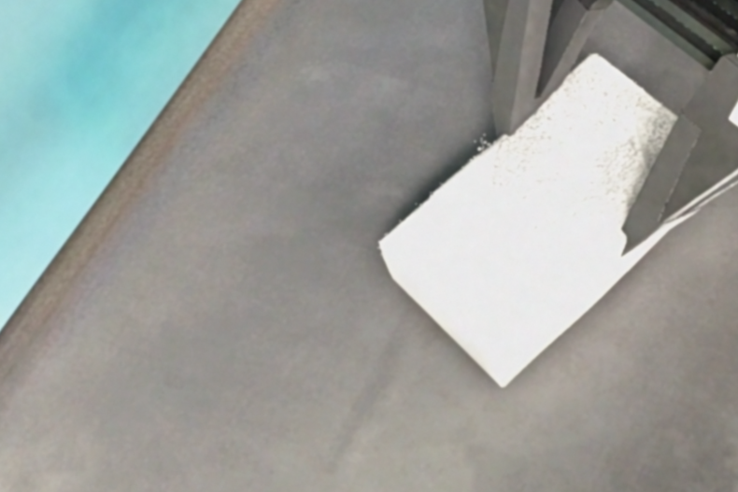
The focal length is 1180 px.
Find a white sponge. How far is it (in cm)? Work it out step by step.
Position in the image: (524, 197)
Opposite edges: (435, 320), (664, 107)
Size in pixels = √((664 - 435)² + (320 - 107)²) = 313 px
Actual size ≈ 10.5 cm
Distance = focal length × actual size / size in pixels = 1180 × 10.5 / 313 = 39.6 cm
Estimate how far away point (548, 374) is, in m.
0.40
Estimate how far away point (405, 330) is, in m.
0.41
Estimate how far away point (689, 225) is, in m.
0.42
